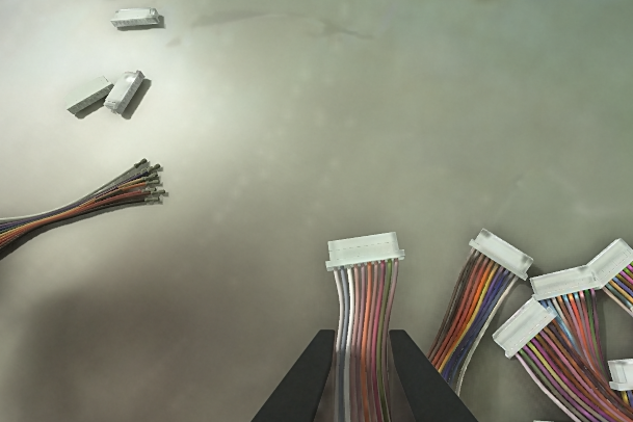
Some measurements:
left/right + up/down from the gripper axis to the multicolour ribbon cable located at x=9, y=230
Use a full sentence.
To line the gripper up with the multicolour ribbon cable located at x=9, y=230, it should move 14.5 centimeters to the left and 0.4 centimeters up.
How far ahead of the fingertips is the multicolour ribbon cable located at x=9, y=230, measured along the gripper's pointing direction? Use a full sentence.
Measured along the approach axis, the fingertips are short of the multicolour ribbon cable located at x=9, y=230 by 6.2 centimeters.
